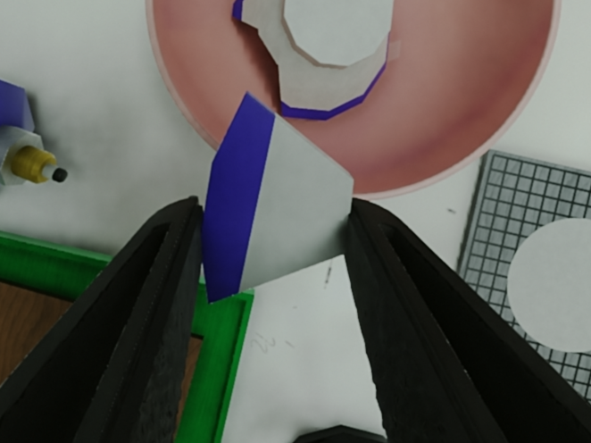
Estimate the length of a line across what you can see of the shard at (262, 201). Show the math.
Actual size: about 2.8 cm
Opposite edges: (206, 194), (348, 213)
Apparent size = sqrt((348 - 206)^2 + (213 - 194)^2) = 143 px
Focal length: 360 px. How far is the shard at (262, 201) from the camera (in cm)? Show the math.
Distance = focal length * actual size / apparent size = 360 * 2.8 / 143 = 7.0 cm
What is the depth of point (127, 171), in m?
0.203
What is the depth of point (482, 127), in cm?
13.7
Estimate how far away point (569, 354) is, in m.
0.197
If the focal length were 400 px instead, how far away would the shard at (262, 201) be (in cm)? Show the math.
Distance = focal length * actual size / apparent size = 400 * 2.8 / 143 = 7.8 cm
